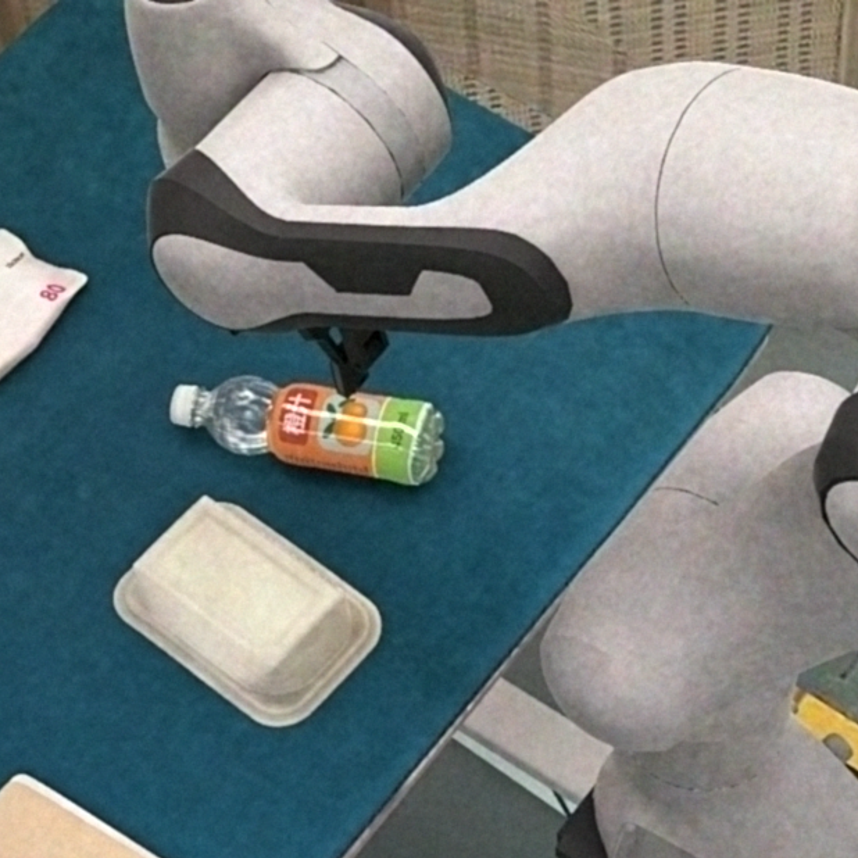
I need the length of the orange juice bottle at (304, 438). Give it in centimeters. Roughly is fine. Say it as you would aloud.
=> Twenty centimetres
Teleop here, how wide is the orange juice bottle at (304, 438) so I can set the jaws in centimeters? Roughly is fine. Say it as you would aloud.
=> Six centimetres
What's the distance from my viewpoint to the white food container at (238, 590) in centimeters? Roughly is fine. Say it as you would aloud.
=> One hundred sixty-six centimetres
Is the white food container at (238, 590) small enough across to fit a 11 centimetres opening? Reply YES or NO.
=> NO
